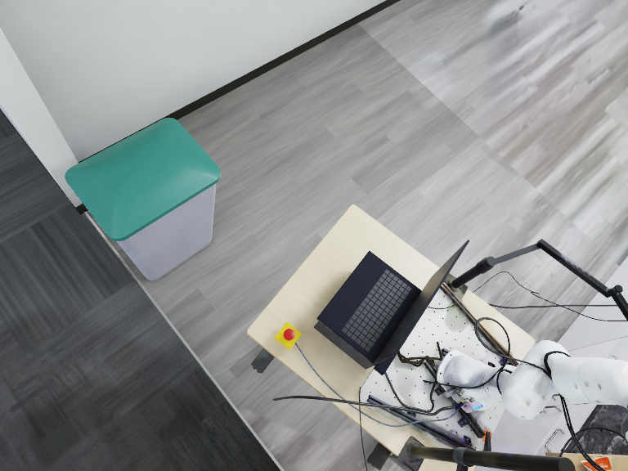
Please tell me the depth of the laptop computer near (367,297) as seen from the camera.
Approximately 1.53 m
Along the viewing direction, how far away is the spot at (203,370)?
Approximately 2.33 m
Can you tell how far the bin lid near (158,172) is from the camera?
Approximately 1.83 m
Estimate depth: the spot at (289,244).
Approximately 2.70 m
i need the depth for the spot at (141,433)
Approximately 2.16 m
What's nearer the camera in this picture, the spot at (235,456) or the spot at (472,203)?
The spot at (235,456)
What's the 3D distance the spot at (472,203) to the bin lid near (158,172)?
Approximately 2.11 m
